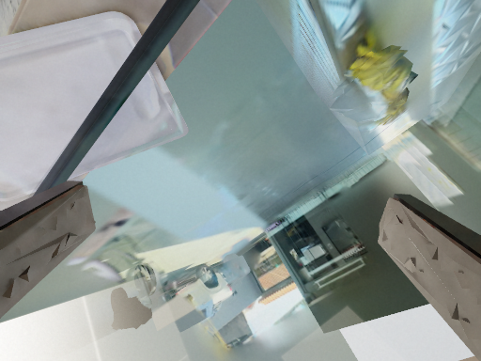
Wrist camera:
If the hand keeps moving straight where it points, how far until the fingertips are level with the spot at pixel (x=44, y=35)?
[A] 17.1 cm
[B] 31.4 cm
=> [B]
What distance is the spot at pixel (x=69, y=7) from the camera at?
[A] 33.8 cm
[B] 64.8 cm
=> [A]
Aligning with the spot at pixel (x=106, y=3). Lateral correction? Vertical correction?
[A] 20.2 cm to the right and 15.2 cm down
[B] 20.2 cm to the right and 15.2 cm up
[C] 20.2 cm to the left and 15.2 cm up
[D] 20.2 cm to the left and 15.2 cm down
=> [C]
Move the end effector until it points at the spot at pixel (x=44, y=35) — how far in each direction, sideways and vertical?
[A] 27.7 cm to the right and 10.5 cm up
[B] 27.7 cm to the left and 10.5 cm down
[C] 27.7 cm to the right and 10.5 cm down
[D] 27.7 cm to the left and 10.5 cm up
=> [D]
